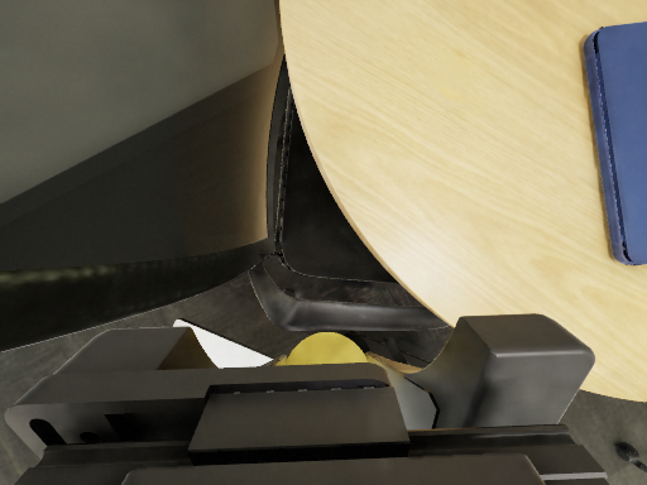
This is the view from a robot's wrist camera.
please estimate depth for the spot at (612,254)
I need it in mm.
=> From the lens, the spot at (612,254) is about 265 millimeters away.
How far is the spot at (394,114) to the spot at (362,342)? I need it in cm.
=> Measured in 3D, the distance from the spot at (394,114) to the spot at (362,342) is 77 centimeters.
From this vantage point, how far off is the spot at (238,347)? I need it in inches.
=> The spot at (238,347) sits 8 inches from the camera.
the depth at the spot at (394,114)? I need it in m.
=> The spot at (394,114) has a depth from the camera of 0.26 meters.
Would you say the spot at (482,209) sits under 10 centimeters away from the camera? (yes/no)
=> No.
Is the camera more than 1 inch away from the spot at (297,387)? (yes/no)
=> Yes.
